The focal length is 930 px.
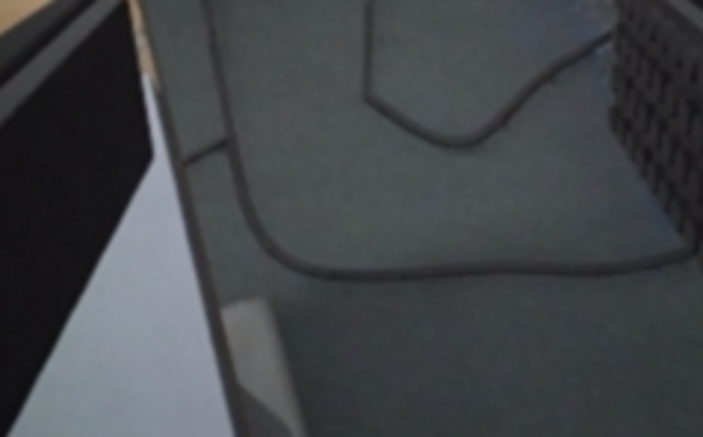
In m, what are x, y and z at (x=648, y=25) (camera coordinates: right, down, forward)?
(0.029, -0.019, 0.089)

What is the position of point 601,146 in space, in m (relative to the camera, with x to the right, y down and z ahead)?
(0.260, -0.076, 0.967)

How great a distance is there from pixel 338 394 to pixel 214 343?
24.12 inches

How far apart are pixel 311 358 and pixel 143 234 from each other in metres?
0.615

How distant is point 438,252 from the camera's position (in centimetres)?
94.2

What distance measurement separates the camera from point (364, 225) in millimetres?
954

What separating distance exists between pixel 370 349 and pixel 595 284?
0.755 feet

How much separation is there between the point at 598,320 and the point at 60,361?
2.282 feet

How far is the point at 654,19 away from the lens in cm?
8.8

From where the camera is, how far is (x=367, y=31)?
39.23 inches

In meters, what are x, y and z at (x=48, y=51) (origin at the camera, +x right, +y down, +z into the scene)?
(-0.028, -0.015, 0.085)

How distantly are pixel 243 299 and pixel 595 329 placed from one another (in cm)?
34.6

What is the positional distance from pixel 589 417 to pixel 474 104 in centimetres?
33.7

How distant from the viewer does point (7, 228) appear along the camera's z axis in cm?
6.9

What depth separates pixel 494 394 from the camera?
2.942 feet

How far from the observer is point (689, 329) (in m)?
0.905

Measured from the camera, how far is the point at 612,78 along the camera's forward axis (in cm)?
10.5

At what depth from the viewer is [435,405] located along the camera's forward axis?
89.6 cm
